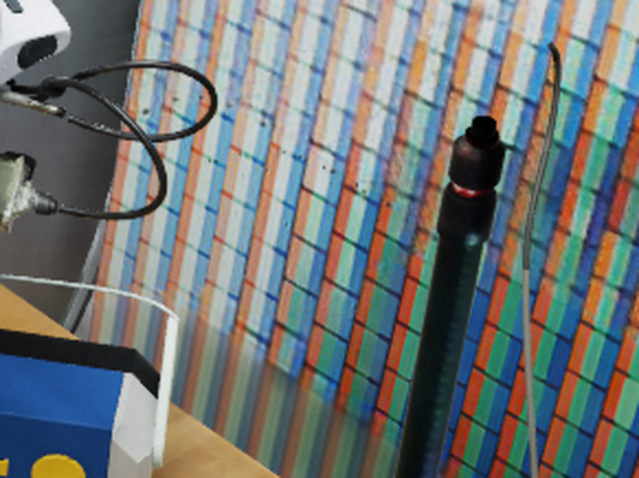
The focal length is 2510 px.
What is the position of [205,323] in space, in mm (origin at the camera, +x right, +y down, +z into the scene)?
(-102, 75, 2240)

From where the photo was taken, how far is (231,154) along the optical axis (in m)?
2.153

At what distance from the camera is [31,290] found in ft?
7.986

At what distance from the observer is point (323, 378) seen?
2165 mm

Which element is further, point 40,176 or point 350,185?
point 40,176

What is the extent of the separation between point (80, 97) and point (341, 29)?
398mm

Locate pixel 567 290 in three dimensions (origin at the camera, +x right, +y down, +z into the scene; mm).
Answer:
(193, 40, 1963)

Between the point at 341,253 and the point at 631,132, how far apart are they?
0.326m

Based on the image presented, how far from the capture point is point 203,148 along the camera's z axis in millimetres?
2173

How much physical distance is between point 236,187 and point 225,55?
11.8 cm

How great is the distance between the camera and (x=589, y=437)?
1995 mm

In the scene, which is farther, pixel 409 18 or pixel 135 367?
pixel 409 18

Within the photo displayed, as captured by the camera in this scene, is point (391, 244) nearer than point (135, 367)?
No

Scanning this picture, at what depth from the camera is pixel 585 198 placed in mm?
1924

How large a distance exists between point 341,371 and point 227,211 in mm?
172

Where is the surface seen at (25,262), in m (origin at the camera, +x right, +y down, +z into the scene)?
(-0.283, 0.022, 2.405)

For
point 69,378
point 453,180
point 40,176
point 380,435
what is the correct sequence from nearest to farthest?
point 453,180, point 69,378, point 380,435, point 40,176

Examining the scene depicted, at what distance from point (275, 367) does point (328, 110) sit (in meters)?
0.260

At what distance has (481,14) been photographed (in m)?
1.933

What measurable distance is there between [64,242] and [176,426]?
58.1 centimetres

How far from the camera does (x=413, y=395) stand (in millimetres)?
1656

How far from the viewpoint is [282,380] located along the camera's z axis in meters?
2.199

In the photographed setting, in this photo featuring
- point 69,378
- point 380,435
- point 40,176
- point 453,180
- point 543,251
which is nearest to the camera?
point 453,180
